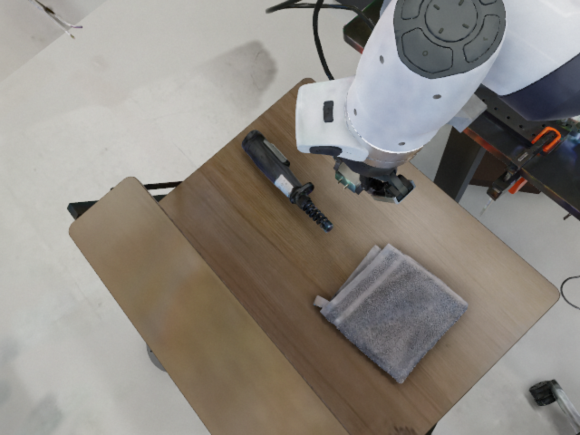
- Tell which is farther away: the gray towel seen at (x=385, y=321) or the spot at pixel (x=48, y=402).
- the spot at pixel (x=48, y=402)
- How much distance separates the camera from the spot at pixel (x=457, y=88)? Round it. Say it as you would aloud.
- twenty-nine centimetres
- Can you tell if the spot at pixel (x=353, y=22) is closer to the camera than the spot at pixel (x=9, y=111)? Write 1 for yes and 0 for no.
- 1
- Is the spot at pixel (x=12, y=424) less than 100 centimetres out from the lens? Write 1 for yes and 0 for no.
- 0
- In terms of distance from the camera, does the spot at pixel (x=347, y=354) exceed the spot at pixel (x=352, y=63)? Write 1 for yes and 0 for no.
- 0
